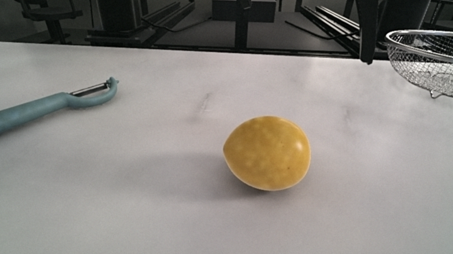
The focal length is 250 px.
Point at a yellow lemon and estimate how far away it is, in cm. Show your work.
Position in the image: (275, 159)
Edge pixels: (223, 153), (310, 153)
Size in pixels = 310 − 223 = 87 px
Physical size ≈ 6.3 cm
Depth = focal length × physical size / size in pixels = 250 × 6.3 / 87 = 18.1 cm
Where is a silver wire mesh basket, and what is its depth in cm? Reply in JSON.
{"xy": [430, 55], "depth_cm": 31.1}
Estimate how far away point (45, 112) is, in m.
0.285
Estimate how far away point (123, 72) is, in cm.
41.7
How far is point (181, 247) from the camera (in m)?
0.161
